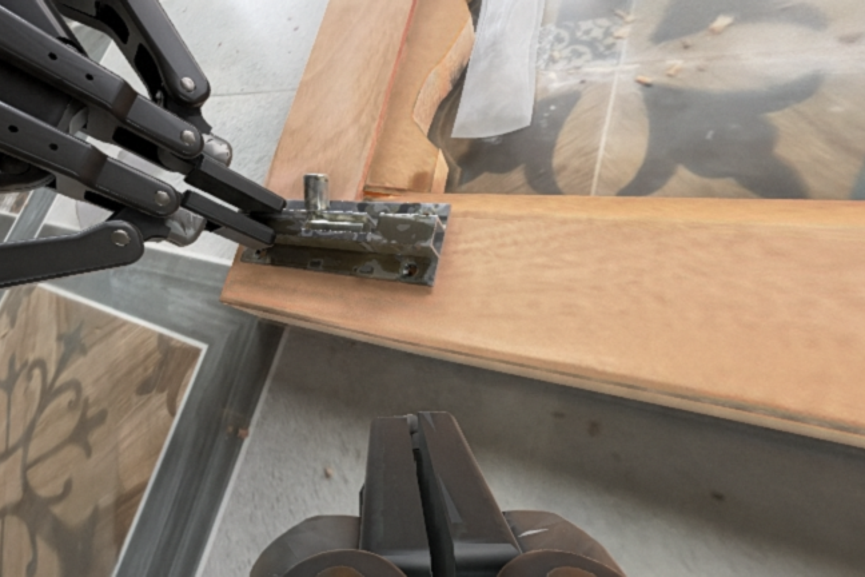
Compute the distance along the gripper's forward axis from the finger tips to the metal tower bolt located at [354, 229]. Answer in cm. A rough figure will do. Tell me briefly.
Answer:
I'd say 8 centimetres.
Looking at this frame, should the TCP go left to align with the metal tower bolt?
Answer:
Yes
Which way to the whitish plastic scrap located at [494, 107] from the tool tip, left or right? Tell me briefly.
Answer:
Right, I think.
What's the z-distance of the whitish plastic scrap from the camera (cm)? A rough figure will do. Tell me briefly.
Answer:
About 18 centimetres from the camera.
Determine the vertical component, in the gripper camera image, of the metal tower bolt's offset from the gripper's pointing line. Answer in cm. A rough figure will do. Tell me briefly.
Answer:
Go 5 centimetres up.
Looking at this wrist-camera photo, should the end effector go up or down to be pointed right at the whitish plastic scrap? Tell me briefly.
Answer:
Up, in the camera frame.
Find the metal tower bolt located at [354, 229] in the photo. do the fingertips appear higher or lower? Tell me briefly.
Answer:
In the photo, the fingertips appear lower than the metal tower bolt located at [354, 229].
